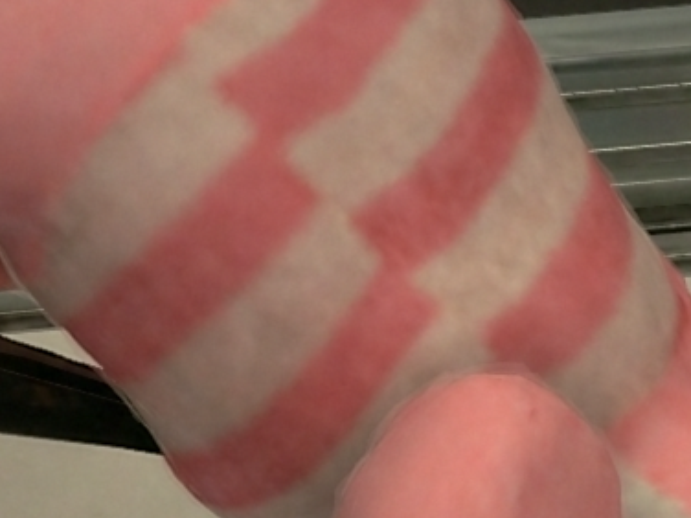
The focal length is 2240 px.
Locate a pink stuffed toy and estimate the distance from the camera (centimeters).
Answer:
[0, 89], 20.5 centimeters

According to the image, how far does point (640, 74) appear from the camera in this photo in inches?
29.85

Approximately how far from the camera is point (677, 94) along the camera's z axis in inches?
29.88

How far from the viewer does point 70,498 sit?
64.7cm

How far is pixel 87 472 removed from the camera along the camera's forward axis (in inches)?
25.73
